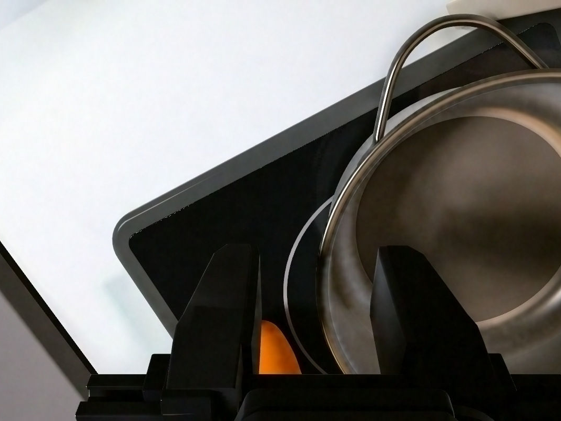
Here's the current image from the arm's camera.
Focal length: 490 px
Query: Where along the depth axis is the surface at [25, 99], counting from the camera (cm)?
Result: 18.8cm
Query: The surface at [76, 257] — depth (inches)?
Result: 8.1in
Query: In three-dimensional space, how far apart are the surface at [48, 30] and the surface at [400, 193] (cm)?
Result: 14.4cm
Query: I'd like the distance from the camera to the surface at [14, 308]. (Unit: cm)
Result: 34.9cm
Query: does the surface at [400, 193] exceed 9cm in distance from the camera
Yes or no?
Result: yes
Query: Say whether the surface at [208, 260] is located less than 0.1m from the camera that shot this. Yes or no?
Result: no
